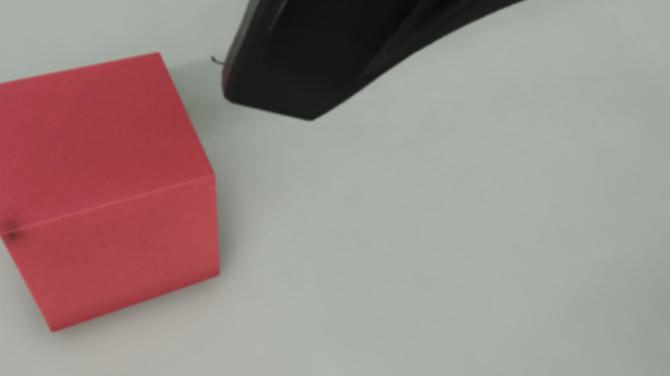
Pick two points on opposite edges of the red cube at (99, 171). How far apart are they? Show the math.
Physical size: about 6.9 cm
Endpoints: (79, 68), (127, 306)
Size in pixels = sqrt((127 - 79)^2 + (306 - 68)^2) = 243 px
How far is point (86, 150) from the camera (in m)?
0.16
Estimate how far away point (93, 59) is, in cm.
25.1
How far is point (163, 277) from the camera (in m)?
0.18
